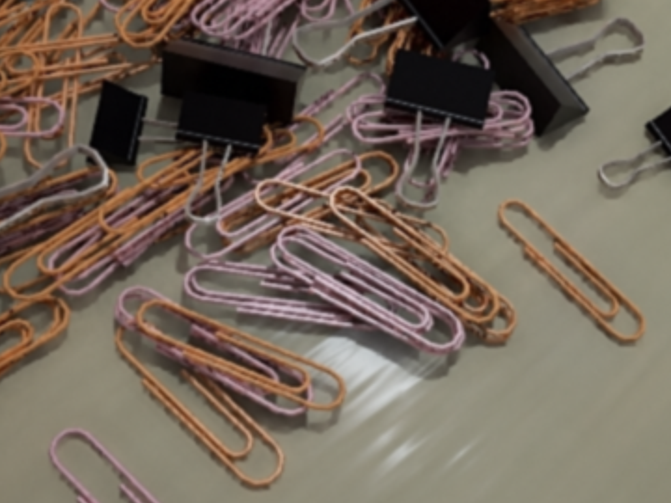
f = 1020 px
Tell me how far it is between point (79,239) and the orange paper clip at (543,259).
=> ~107 millimetres
I need the actual distance from point (30,94) to point (140,394), not the on-screen one.
=> ~78 millimetres
What distance is there between point (69,407) and point (23,416)?
=> ~9 millimetres
How far away does the orange paper clip at (543,259) sit from the point where this was shot?
=> ~245 millimetres
Estimate how far from the lens point (23,416) is.
=> ~218 millimetres
